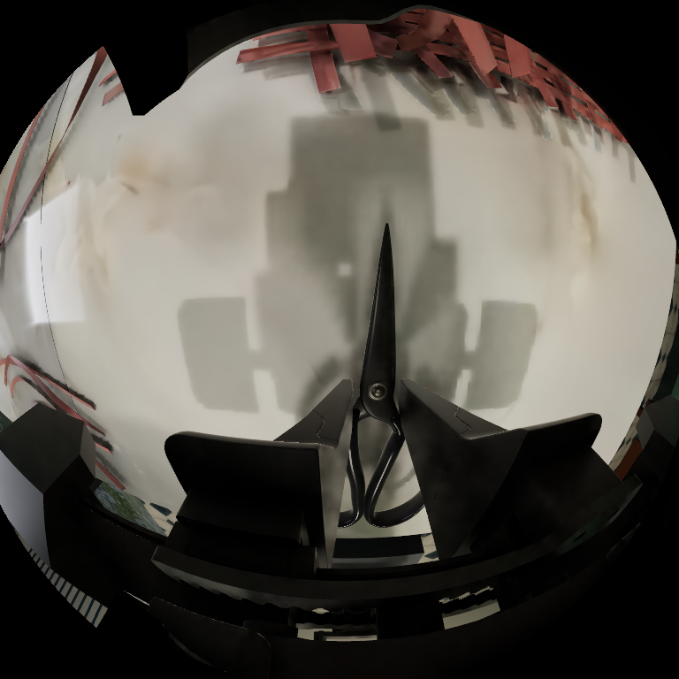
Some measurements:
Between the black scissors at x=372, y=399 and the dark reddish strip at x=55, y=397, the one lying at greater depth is the dark reddish strip.
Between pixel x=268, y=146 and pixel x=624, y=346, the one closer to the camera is pixel x=268, y=146.
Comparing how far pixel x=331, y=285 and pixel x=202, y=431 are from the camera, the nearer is pixel x=331, y=285.
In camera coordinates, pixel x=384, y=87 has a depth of 8.1 cm.
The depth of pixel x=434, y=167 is 9.6 cm.
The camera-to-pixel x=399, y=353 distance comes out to 12.5 cm.
